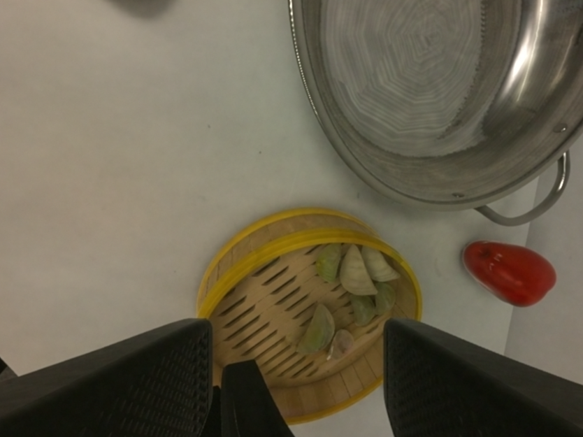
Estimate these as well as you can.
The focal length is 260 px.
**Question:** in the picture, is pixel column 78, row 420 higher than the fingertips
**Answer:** No.

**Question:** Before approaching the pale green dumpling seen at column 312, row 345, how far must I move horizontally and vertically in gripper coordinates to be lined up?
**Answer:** Right by 0.007 m, down by 0.094 m.

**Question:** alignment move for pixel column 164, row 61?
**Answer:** Left by 0.101 m, up by 0.148 m.

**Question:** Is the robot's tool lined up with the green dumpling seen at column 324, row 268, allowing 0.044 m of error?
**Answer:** Yes.

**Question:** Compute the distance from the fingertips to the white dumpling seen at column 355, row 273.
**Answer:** ~0.185 m.

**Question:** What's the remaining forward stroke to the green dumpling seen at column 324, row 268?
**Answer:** ~0.172 m.

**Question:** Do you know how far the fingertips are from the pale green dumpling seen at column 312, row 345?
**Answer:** ~0.218 m.

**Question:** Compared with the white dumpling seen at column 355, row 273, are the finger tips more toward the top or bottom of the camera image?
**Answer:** Bottom.

